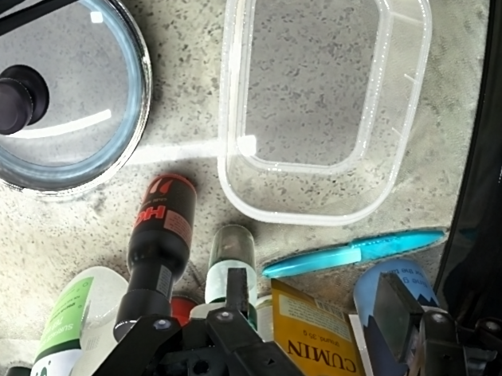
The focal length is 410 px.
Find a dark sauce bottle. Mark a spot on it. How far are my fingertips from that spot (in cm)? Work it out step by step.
Where the fingertips would meet: at (310, 287), depth ≈ 17.2 cm
Dark sauce bottle: at (175, 216), depth ≈ 29.8 cm
Ahead = object depth - fingertip depth = 29.8 - 17.2 = 12.6 cm
Right of the fingertips ≈ -7.9 cm
Down from the fingertips ≈ -3.7 cm
Distance = √(ahead² + right² + down²) = √(12.6² + (-7.9)² + (-3.7)²) = 15.3 cm
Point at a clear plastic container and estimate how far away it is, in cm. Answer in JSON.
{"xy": [288, 48], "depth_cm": 27.7}
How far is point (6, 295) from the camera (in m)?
0.442
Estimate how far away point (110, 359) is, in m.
0.097
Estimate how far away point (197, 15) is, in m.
0.266
